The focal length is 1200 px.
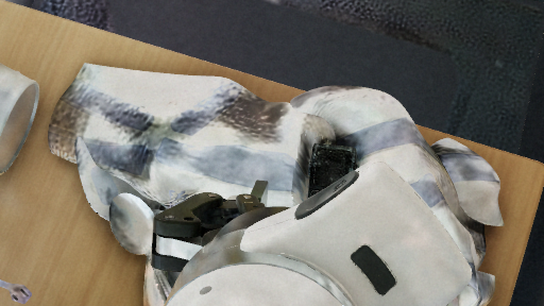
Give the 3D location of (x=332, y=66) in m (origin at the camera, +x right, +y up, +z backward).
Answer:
(0.070, 0.102, -1.403)

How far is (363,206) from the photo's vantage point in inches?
18.77

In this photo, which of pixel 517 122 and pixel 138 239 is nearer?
pixel 138 239

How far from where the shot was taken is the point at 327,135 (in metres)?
0.74

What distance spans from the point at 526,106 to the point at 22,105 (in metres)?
0.76

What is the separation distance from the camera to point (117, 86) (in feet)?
2.60

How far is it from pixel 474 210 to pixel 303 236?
286mm

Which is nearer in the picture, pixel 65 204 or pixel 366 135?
pixel 366 135

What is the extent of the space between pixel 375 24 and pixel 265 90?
638mm

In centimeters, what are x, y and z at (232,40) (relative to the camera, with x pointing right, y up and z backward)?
(-4.7, 13.3, -142.1)

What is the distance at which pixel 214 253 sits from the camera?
0.49 meters

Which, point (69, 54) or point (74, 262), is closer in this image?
point (74, 262)

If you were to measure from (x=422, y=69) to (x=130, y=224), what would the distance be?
70.3 centimetres

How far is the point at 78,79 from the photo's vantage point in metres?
0.81

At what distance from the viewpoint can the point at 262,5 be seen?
4.716 feet

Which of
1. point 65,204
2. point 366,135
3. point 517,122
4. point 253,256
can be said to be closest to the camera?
point 253,256

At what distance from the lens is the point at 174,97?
2.544ft

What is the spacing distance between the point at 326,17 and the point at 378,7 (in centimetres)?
6.3

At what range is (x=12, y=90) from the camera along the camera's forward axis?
744 mm

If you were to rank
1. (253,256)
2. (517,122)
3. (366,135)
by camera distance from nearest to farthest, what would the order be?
(253,256) → (366,135) → (517,122)

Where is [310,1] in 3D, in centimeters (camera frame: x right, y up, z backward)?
(4.7, 18.2, -143.7)

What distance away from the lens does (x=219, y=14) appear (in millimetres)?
1435

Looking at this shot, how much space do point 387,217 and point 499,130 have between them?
35.97 inches
